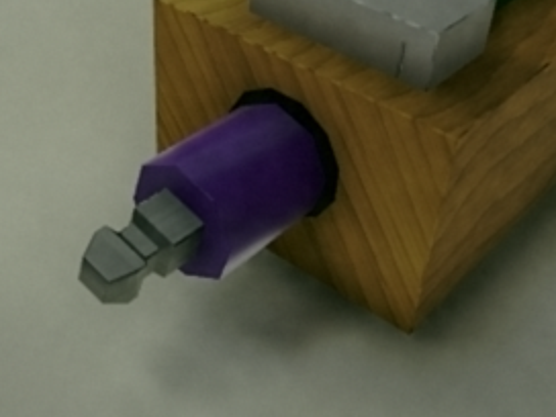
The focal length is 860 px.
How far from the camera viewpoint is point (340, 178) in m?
0.128

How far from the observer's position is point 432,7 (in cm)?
11.9

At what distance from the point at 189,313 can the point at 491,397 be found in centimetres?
4.8

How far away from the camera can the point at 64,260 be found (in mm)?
143

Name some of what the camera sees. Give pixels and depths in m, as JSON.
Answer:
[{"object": "spindle", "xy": [246, 162], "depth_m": 0.119}]

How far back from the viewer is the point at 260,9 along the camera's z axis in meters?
0.132

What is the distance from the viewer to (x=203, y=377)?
127 mm

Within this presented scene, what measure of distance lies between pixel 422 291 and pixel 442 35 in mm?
39

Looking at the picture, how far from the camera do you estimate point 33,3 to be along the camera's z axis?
0.212 m

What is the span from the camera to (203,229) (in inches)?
4.60

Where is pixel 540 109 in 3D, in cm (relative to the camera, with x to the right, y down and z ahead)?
(4.2, -1.6, 13.6)

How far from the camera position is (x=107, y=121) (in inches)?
6.90

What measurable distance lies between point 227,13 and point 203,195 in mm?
35

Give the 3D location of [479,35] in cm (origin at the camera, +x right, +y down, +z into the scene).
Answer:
(3.0, -2.5, 12.5)
